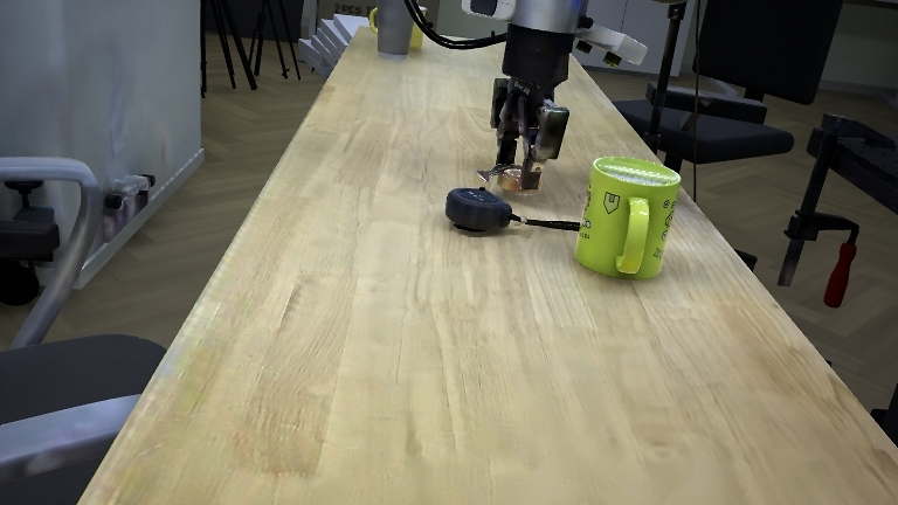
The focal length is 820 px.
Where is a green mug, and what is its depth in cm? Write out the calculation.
Position in the image: (634, 246)
Edges: (583, 209), (669, 227)
Span in the image = √((669 - 583)² + (227 - 209)²) = 88 px
Physical span ≈ 8.2 cm
Depth = focal length · physical span / span in the image = 820 · 8.2 / 88 = 76.4 cm
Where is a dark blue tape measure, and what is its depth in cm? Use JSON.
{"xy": [482, 209], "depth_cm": 82.4}
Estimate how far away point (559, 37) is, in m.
0.864
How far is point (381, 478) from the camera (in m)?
0.478
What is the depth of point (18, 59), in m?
1.814
